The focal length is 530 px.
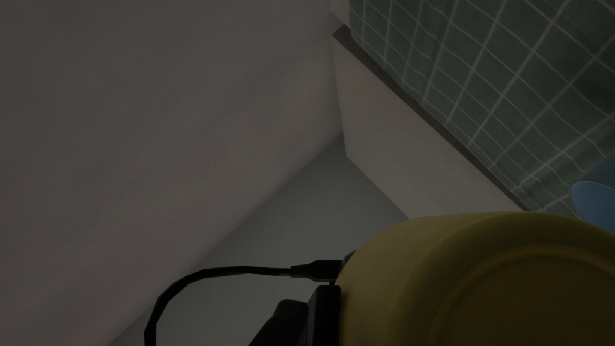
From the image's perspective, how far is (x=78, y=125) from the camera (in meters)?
0.506

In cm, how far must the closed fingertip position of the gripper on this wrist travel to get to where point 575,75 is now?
35.5

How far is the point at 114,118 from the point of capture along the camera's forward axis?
0.542 m

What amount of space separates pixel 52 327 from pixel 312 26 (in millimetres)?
663

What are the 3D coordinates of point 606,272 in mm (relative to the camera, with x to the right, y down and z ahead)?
(52, 17, 93)

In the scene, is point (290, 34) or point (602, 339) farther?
point (290, 34)

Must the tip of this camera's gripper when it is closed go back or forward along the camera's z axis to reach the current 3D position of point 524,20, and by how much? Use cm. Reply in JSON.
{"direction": "forward", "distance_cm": 29.7}

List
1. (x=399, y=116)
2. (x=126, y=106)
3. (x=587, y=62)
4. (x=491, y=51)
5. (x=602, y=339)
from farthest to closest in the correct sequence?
(x=399, y=116)
(x=126, y=106)
(x=491, y=51)
(x=587, y=62)
(x=602, y=339)

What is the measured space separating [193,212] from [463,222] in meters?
0.921

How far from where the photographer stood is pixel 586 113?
0.435 meters

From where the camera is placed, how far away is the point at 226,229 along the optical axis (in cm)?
129.2

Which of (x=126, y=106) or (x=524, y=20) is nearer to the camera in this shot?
(x=524, y=20)

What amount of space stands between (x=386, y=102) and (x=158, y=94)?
38.0 centimetres

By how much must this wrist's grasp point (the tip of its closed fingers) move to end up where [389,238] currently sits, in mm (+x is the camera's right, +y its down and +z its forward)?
(-25, -22, 27)

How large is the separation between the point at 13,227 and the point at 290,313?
0.549 metres

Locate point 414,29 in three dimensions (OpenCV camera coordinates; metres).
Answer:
(0.115, -0.154, 0.572)

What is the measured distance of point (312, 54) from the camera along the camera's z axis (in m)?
0.809

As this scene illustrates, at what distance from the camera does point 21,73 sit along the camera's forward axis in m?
0.400

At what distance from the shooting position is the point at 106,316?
1.110 m

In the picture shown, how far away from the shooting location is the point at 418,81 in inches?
26.04

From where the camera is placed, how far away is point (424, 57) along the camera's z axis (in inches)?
23.63

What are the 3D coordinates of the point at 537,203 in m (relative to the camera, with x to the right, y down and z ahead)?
(0.273, 0.037, 0.635)

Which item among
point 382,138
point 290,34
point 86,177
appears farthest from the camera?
point 382,138

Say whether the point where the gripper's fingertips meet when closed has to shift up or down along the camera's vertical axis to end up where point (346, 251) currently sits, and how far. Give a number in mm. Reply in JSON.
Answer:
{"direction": "down", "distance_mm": 158}

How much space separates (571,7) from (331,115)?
0.828 m

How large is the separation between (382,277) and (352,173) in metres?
1.276

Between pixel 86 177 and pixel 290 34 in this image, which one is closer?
pixel 86 177
